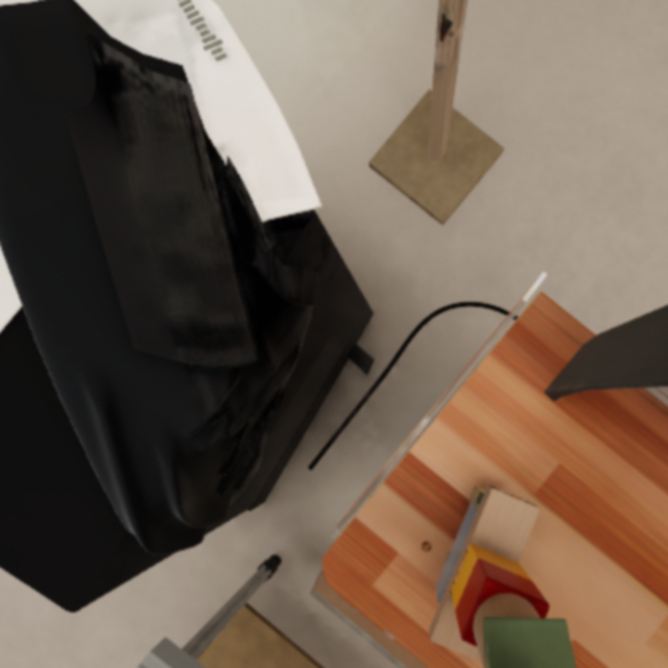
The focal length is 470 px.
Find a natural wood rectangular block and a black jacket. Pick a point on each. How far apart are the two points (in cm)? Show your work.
Natural wood rectangular block: at (498, 520), depth ≈ 25.8 cm
Black jacket: at (178, 368), depth ≈ 35.5 cm
Gap in the image plane ≈ 24.1 cm
Depth gap = 35.5 − 25.8 = 9.7 cm
Straight-line distance = √(gap in the image plane² + depth gap²) = √(24.1² + 9.7²) = 26.0 cm
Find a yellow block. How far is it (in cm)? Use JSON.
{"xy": [473, 552], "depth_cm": 24.3}
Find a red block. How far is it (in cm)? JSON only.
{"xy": [492, 582], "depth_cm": 19.9}
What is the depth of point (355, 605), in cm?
33.0
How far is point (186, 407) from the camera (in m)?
0.353
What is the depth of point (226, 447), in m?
0.416
